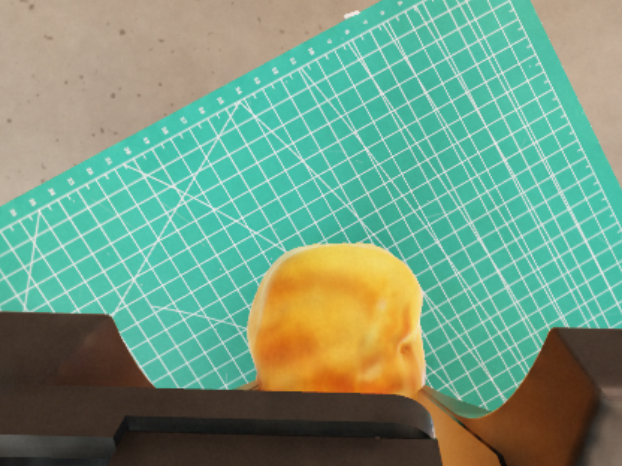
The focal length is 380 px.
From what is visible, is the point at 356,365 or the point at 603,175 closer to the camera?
the point at 356,365

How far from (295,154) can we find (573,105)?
14.6cm

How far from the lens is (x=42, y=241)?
0.202 m

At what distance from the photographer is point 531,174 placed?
7.31 inches

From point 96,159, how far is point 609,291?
271 mm

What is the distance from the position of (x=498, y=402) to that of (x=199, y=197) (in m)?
0.190

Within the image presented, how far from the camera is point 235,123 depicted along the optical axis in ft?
0.613

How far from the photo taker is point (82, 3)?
2.820 feet

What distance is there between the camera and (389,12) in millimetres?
173

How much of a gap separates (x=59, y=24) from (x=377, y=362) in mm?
1071

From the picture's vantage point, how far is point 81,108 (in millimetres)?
905

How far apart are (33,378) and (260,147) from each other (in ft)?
0.505

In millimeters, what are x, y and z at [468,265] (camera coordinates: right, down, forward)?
(83, 16, 196)

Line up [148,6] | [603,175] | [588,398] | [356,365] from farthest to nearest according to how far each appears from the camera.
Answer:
[148,6]
[603,175]
[356,365]
[588,398]

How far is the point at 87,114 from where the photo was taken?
0.907m

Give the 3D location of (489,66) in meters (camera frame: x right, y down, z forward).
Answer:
(0.091, -0.085, 0.176)

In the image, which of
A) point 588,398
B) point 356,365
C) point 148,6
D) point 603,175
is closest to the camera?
point 588,398

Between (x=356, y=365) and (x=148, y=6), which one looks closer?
(x=356, y=365)

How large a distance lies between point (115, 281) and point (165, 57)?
2.716ft

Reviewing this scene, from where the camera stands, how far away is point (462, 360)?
20.6 cm

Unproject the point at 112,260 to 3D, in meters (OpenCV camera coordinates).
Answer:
(-0.094, 0.011, 0.202)

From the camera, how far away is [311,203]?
0.634 feet

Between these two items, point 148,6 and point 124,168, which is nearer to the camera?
point 124,168
